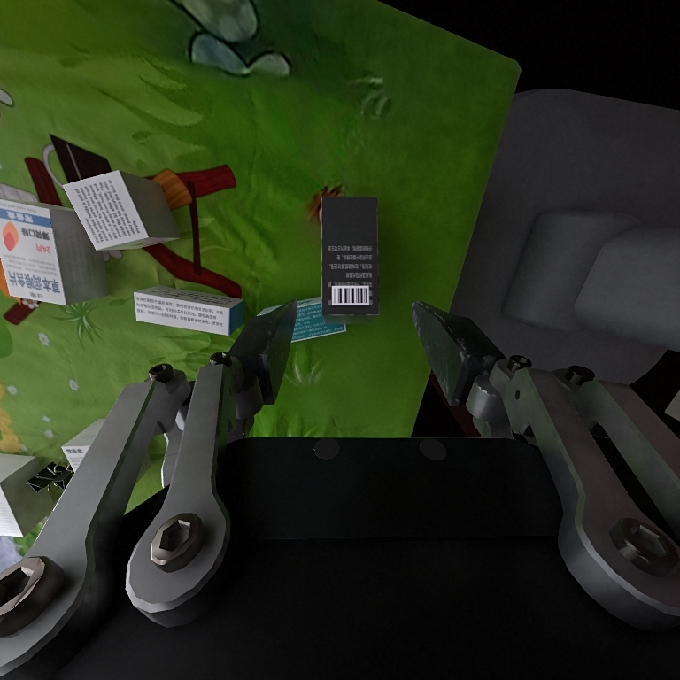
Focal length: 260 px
[INFO] point column 63, row 210 distance to camera: 18.0 centimetres
[INFO] proximity winner the narrow white box at pixel column 200, row 318 vs the black binder clip at pixel column 34, row 482: The narrow white box
[INFO] lens-to-black box at pixel column 354, row 282 distance: 16.7 centimetres
[INFO] real distance the narrow white box at pixel column 200, row 318 to the black box at pixel column 354, row 282: 12.5 centimetres
[INFO] direct distance point column 679, row 234–the black binder clip at pixel column 34, row 482: 85.0 centimetres
[INFO] point column 588, row 161 distance from lens: 43.8 centimetres
[INFO] distance between point column 588, row 161 and point column 333, row 654: 67.4 centimetres
